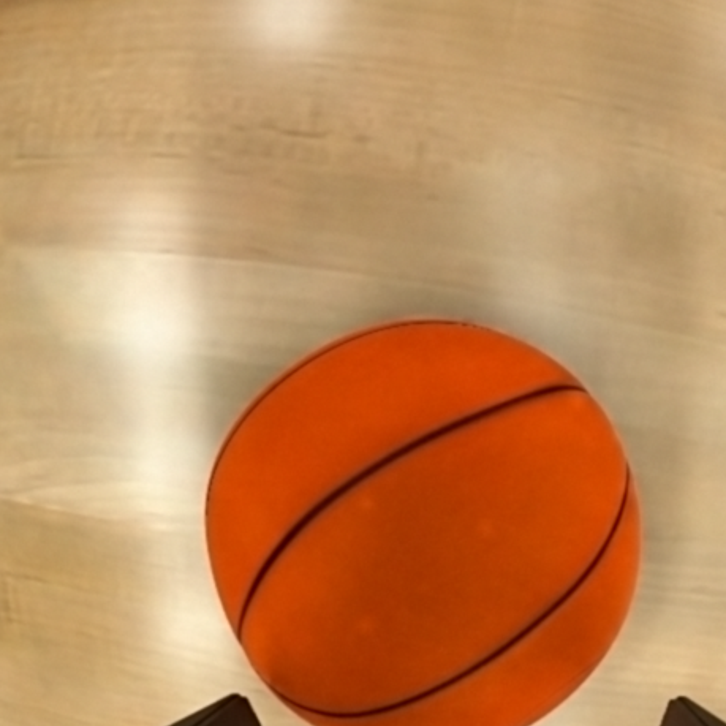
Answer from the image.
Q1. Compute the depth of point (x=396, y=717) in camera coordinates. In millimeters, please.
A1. 100 mm

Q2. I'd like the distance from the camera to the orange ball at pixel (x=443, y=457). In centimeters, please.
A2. 10.2 cm

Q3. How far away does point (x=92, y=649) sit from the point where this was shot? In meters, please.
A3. 0.207 m

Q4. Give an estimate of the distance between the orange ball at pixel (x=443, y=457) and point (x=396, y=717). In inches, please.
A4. 1.7 in

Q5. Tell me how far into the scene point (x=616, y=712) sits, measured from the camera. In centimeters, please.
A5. 17.5 cm

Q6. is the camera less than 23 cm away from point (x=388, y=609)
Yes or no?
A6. Yes

